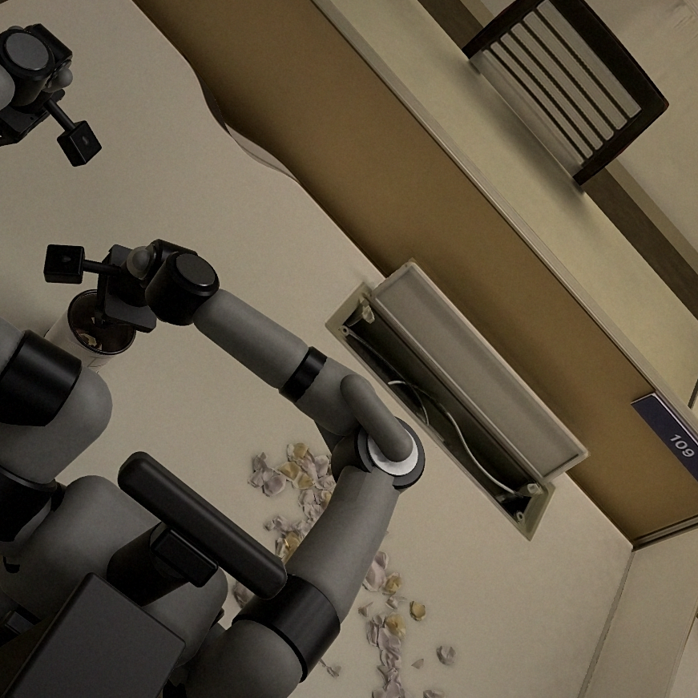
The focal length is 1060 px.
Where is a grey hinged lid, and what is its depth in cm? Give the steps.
Pixel: (462, 370)
Edge pixels: (389, 276), (568, 469)
Size in pixels = sqrt((568 - 389)**2 + (469 - 276)**2) = 263 px
True size ~ 46.1 cm
Depth = focal length * true size / size in pixels = 1060 * 46.1 / 263 = 185.8 cm
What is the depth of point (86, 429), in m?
0.996
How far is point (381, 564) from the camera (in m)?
1.558
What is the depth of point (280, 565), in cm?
95.9
